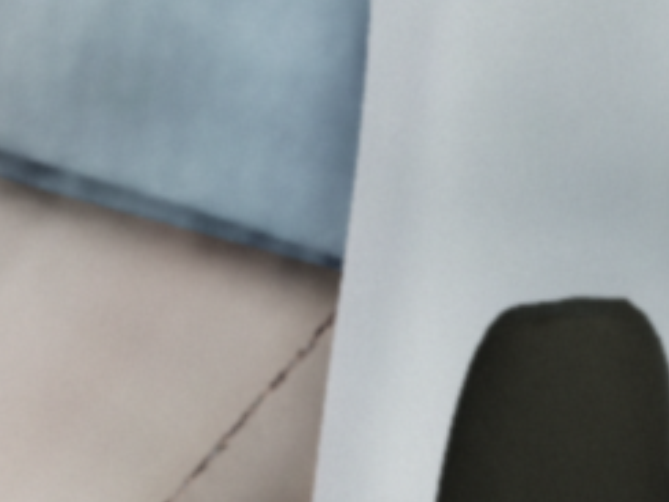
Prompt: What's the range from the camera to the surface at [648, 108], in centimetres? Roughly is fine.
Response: 8 cm

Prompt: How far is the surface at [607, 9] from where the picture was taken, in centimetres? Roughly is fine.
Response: 8 cm

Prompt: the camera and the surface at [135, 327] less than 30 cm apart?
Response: Yes

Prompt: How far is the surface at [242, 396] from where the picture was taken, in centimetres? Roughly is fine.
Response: 12 cm

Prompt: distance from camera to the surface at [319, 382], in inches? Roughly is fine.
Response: 5 in

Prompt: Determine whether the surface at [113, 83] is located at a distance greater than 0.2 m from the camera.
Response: No

